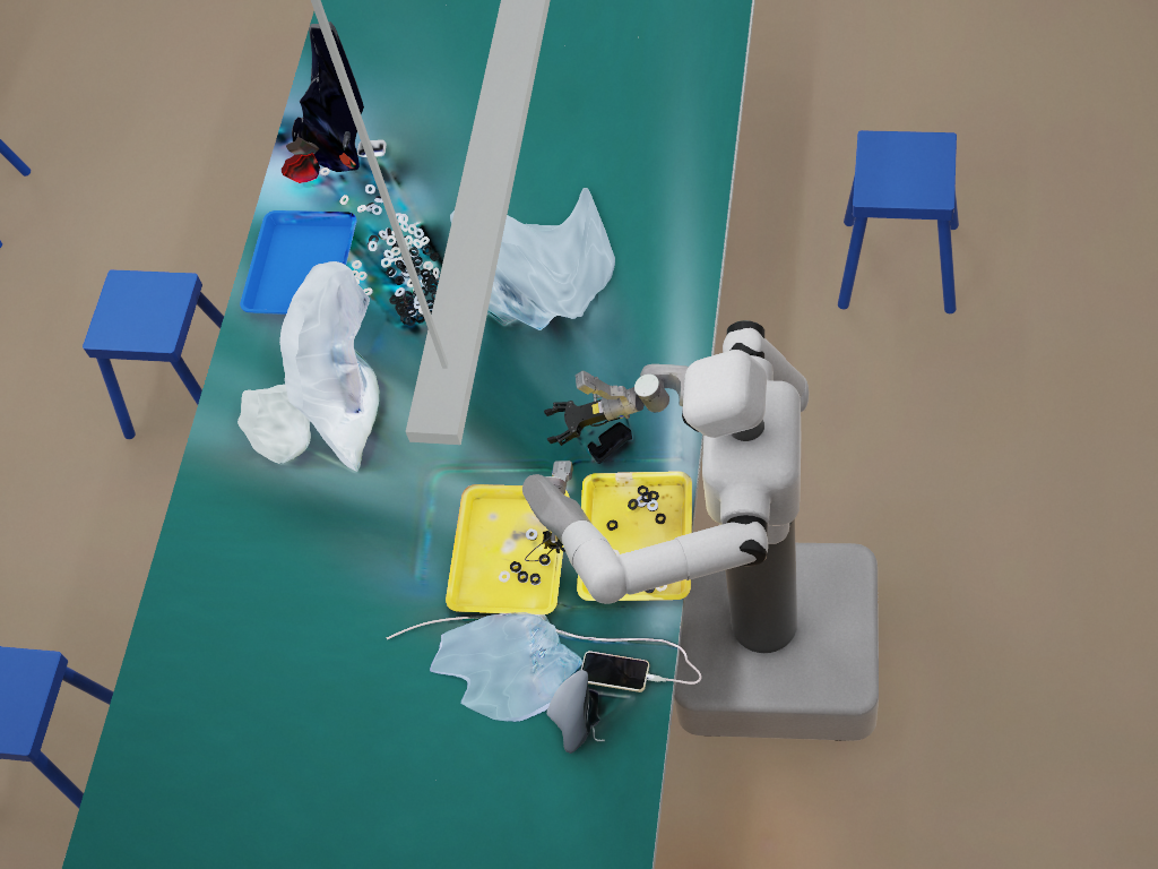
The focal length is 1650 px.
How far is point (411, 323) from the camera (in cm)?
426.4
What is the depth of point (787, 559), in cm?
381.4
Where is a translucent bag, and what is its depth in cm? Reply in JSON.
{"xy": [578, 258], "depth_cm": 421.3}
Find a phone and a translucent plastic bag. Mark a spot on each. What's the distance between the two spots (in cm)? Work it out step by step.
Phone: pixel (610, 674), depth: about 369.6 cm
Translucent plastic bag: pixel (512, 670), depth: about 371.9 cm
Offset in the image plane: about 21.9 cm
Depth offset = 371.9 - 369.6 = 2.3 cm
Total distance = sqrt(offset in the image plane^2 + depth offset^2) = sqrt(21.9^2 + 2.3^2) = 22.0 cm
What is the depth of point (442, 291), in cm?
261.0
